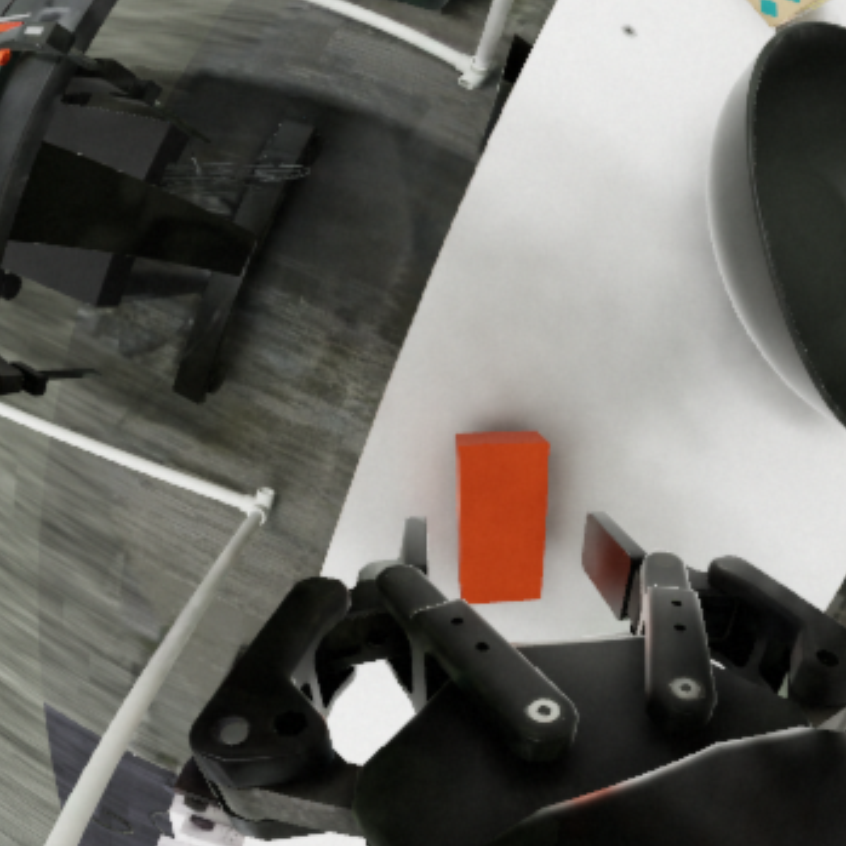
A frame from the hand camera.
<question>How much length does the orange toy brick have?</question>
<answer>Approx. 7cm</answer>
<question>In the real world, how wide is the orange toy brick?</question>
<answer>Approx. 3cm</answer>
